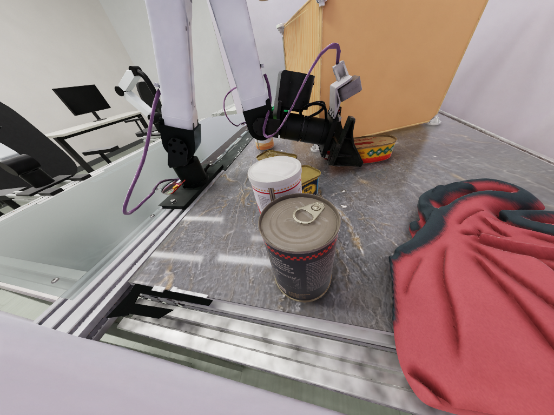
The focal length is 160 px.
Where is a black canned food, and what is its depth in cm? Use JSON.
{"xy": [283, 221], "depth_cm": 15.1}
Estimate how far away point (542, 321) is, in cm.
11.6
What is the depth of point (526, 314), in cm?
12.4
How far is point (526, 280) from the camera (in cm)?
13.7
